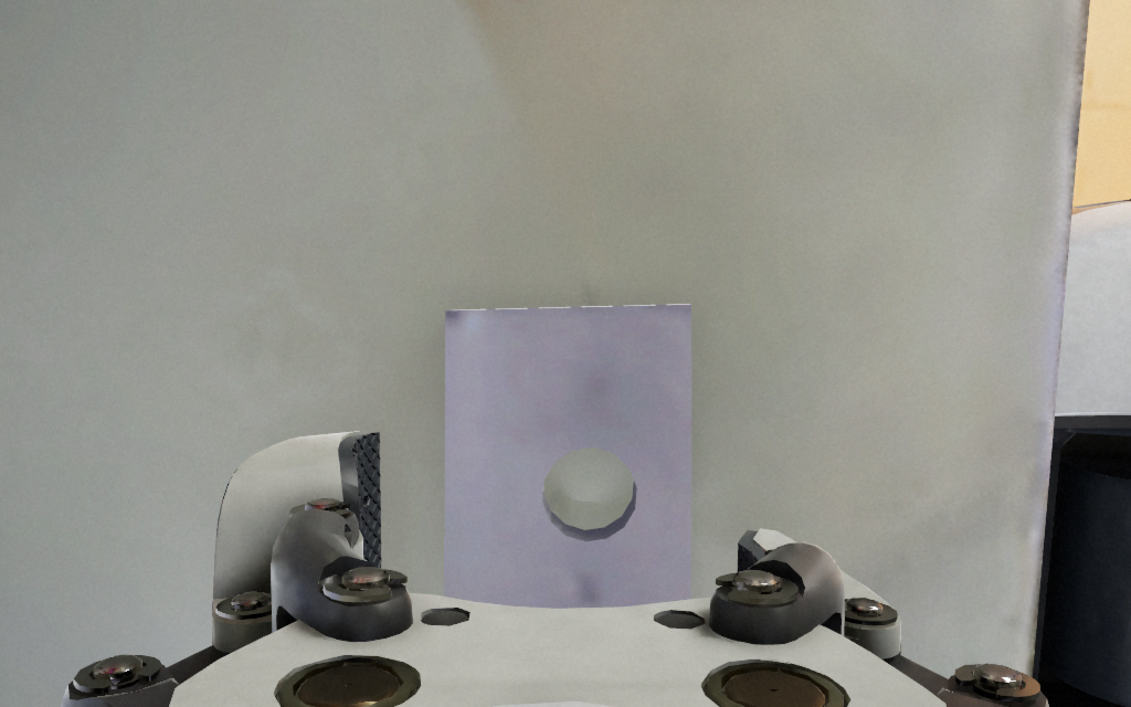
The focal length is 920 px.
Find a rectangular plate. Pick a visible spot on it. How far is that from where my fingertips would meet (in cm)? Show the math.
Where the fingertips would meet: pixel (559, 565), depth ≈ 18.5 cm
Rectangular plate: pixel (599, 366), depth ≈ 18.1 cm
Ahead = object depth - fingertip depth = 18.1 - 18.5 = -0.4 cm
Right of the fingertips ≈ 0.8 cm
Down from the fingertips ≈ -4.0 cm
Straight-line distance = sqrt(ahead^2 + right^2 + down^2) = sqrt((-0.4)^2 + 0.8^2 + (-4.0)^2) = 4.1 cm
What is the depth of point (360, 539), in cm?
13.0
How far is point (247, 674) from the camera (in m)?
0.086
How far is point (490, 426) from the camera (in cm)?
18.1
